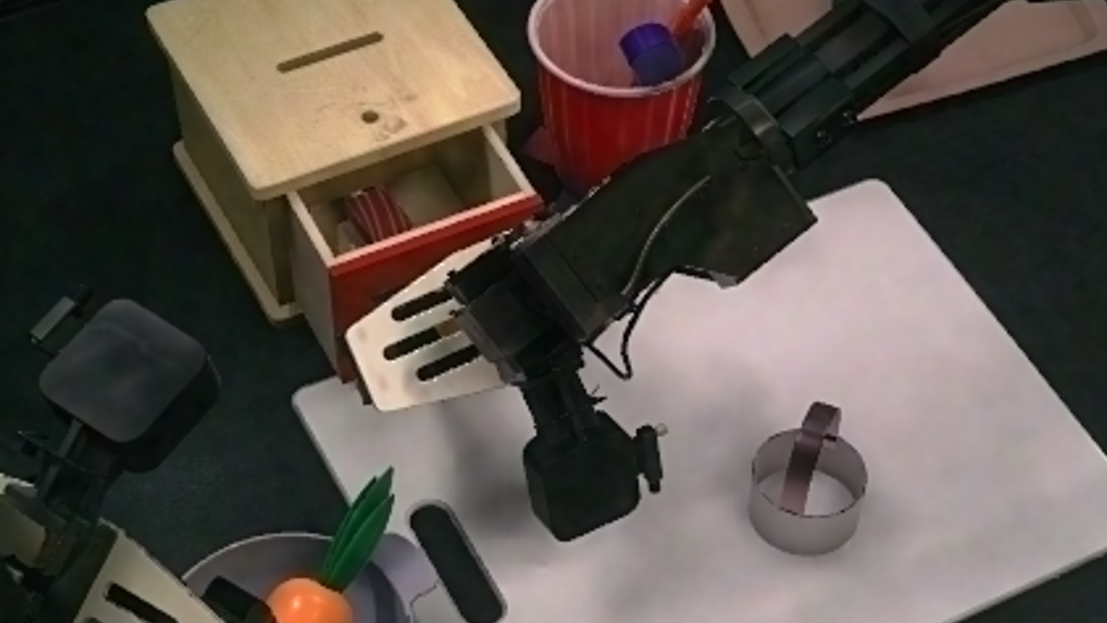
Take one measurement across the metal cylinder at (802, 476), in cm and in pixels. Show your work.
Physical size ≈ 5.8 cm
Edge pixels: (752, 467), (864, 489)
Size in the image = √((864 − 752)² + (489 − 467)²) = 114 px
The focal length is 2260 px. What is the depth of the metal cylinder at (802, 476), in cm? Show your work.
Depth = focal length × physical size ÷ size in the image = 2260 × 5.8 ÷ 114 = 115.0 cm
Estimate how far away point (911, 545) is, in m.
1.13
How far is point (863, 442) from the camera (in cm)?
116.5
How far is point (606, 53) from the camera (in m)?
1.27
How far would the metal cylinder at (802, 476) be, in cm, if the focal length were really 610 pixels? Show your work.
Depth = focal length × physical size ÷ size in the image = 610 × 5.8 ÷ 114 = 31.0 cm
